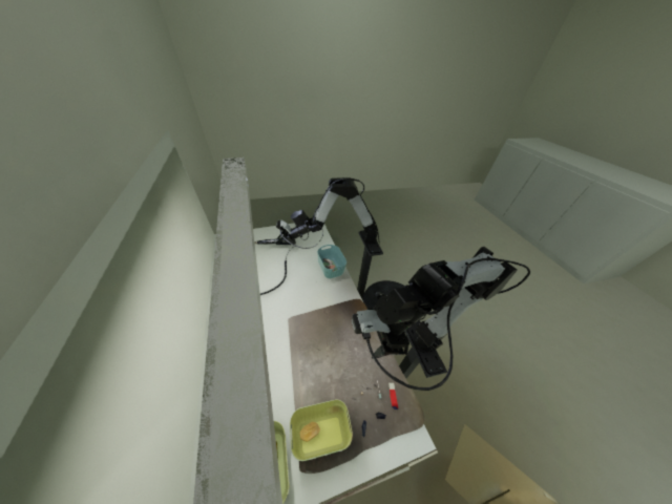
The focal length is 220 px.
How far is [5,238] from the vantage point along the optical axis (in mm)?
618

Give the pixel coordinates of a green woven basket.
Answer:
(327, 442)

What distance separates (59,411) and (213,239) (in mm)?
1042

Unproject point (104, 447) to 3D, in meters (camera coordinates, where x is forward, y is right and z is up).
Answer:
(0.355, -0.380, -0.321)

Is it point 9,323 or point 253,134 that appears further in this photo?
point 253,134

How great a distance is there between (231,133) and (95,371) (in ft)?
8.712

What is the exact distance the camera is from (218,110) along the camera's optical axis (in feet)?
7.377

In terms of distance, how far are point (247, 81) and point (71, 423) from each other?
8.877 feet

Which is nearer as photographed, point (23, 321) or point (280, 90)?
point (23, 321)

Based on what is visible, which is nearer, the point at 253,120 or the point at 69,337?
the point at 69,337

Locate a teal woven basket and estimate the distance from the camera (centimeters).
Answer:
(334, 255), 116.4 centimeters

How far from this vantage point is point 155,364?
525 mm

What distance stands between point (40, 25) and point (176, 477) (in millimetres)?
1549

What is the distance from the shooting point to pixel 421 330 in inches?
29.33

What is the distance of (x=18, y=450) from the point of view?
0.828 ft

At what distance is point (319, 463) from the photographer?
60.0 cm

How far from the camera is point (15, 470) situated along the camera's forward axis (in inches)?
9.70

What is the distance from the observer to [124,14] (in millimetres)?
1265

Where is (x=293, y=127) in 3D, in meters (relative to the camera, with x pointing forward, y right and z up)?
(2.503, -0.491, 1.437)
